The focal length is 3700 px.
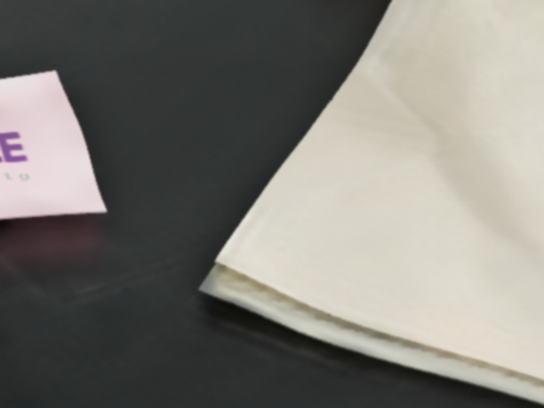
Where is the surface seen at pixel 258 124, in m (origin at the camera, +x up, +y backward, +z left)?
(0.012, -0.553, 0.002)

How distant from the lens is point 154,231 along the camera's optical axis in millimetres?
530

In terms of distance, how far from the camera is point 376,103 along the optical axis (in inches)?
21.88

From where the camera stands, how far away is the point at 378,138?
548 millimetres

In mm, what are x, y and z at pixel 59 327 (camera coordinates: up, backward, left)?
(-17, -511, 29)

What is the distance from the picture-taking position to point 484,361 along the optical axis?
19.94 inches

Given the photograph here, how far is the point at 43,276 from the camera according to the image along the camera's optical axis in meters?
0.520

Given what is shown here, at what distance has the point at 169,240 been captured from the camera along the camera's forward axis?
528 mm

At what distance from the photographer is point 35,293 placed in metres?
0.516

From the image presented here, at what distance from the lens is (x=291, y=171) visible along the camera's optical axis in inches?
21.19

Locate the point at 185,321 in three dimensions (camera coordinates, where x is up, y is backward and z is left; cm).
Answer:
(-1.6, -51.4, 1.2)

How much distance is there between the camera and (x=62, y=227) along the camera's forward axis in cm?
52.9
